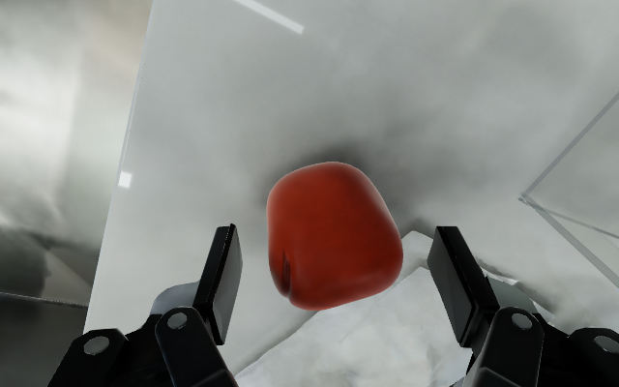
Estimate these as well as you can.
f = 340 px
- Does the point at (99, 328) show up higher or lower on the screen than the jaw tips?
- lower
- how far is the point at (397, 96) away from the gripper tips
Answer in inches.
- approximately 2.3 inches
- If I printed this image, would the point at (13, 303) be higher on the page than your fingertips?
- no
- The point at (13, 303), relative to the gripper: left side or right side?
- left
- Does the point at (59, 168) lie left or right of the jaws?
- left
